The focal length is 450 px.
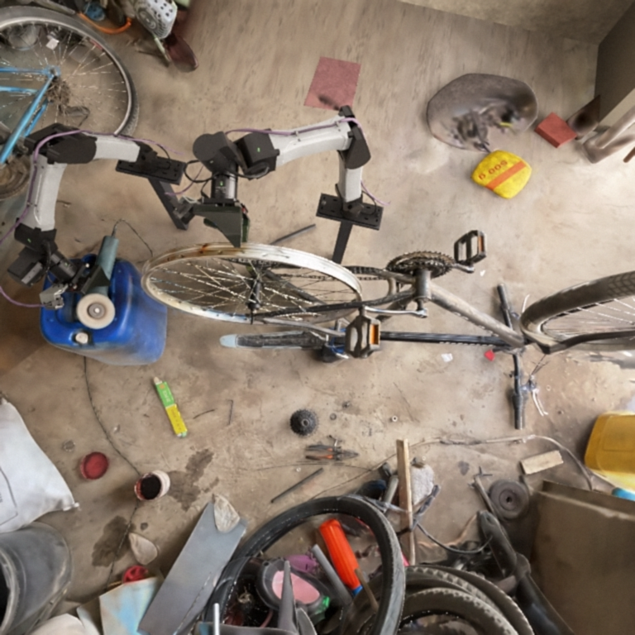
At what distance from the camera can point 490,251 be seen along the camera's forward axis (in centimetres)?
195.3

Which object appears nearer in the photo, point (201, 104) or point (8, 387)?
point (8, 387)

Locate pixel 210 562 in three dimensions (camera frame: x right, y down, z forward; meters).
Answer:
(-0.366, 0.837, 1.547)

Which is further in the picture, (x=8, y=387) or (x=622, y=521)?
(x=8, y=387)

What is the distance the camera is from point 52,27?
1891 mm

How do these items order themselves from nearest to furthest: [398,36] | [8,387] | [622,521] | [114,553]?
1. [622,521]
2. [114,553]
3. [8,387]
4. [398,36]

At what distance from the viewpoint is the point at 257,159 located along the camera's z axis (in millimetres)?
944

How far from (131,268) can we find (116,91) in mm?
1118

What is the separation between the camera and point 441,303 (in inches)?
46.97

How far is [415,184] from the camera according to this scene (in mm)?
2008

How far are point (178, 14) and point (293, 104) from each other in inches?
28.63

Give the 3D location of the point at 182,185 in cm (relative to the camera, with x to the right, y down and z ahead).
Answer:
(-58.2, -56.8, 194.8)

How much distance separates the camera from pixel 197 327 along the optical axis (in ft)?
5.942

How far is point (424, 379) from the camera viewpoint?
1812mm

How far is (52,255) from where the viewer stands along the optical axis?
1.190m

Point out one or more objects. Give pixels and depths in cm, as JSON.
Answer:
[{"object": "wooden plank", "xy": [407, 493], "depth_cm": 160.9}, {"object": "grey green angle grinder", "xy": [97, 316], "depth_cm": 128.3}, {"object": "bicycle", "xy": [534, 324], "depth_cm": 122.1}, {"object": "black tyre", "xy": [359, 508], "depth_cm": 146.0}]

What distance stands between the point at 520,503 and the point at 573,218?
1.238 metres

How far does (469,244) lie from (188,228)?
46.31 inches
